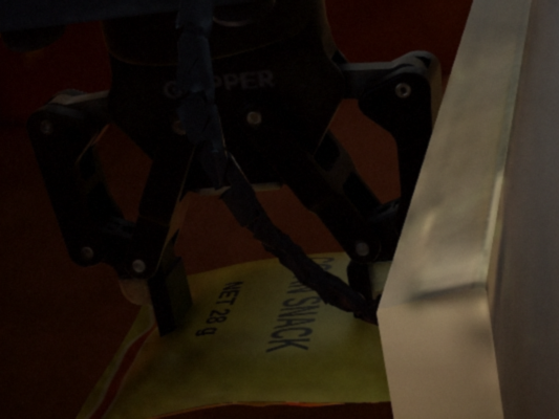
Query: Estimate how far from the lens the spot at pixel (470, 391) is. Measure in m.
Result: 0.255m.
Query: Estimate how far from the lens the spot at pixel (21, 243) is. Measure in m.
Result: 0.843m.
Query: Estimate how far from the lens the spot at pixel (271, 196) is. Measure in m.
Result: 0.846m.
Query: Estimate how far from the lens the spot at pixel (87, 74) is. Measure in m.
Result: 1.069m.
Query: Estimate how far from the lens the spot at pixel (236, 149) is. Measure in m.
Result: 0.504m.
